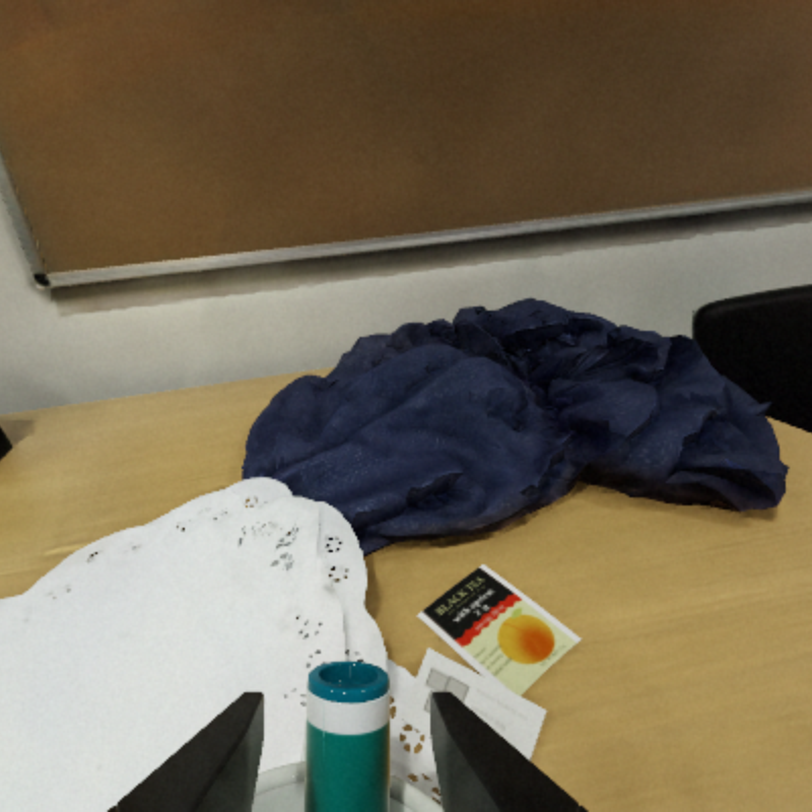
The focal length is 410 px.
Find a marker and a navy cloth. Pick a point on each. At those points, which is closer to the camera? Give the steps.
Marker: at (335, 729), depth: about 8.5 cm
Navy cloth: at (498, 415), depth: about 34.3 cm
Depths: 8.5 < 34.3
Closer to the camera: marker
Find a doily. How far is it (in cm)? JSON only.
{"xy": [364, 632], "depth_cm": 21.1}
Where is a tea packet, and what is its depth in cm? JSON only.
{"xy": [490, 640], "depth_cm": 21.7}
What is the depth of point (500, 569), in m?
0.263
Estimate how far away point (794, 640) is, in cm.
20.4
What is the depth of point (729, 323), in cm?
63.3
